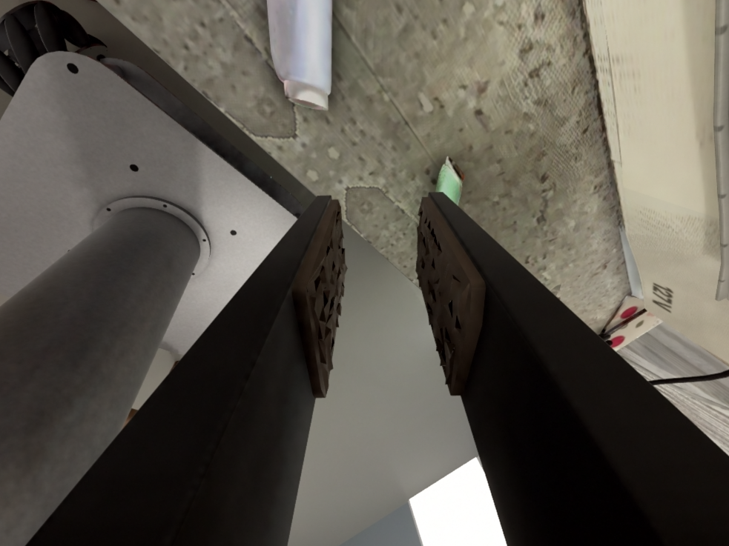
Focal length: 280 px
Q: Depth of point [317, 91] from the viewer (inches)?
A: Around 4.4 in
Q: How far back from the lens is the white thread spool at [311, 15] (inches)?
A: Around 3.8 in
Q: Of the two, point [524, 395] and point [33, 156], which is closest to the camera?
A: Point [524, 395]
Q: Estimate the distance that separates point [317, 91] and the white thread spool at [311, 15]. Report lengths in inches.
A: Around 0.9 in
